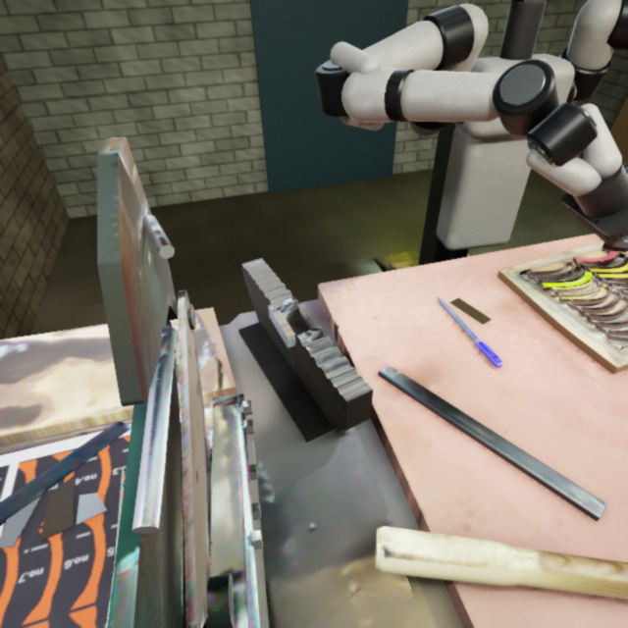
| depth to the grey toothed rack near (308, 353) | 507 millimeters. |
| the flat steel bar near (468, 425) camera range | 485 millimeters. |
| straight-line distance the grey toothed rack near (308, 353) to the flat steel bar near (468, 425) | 196 millimeters. |
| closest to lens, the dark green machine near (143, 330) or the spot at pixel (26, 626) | The dark green machine near (143, 330). |
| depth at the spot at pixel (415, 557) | 365 millimeters. |
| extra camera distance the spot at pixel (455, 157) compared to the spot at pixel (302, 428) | 448 millimeters. |
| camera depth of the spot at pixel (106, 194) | 254 millimeters. |
